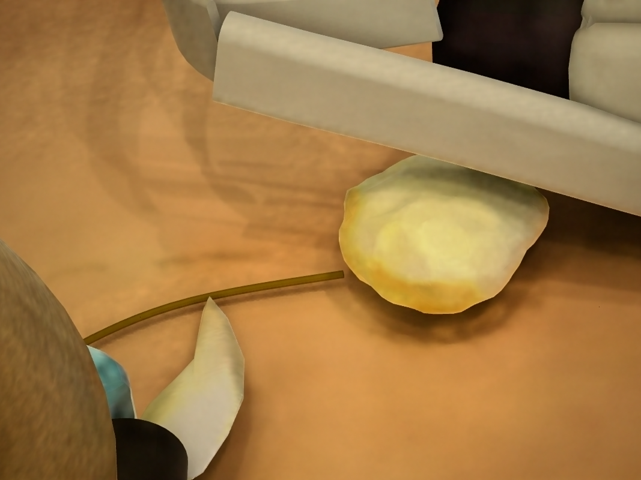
* **distance from camera to the point at [611, 56] (centimeters):** 59.0
* **camera depth of the point at [604, 282] (centimeters):** 64.5
* **the point at [279, 392] compared to the point at [3, 359], nearer:** point at [3, 359]
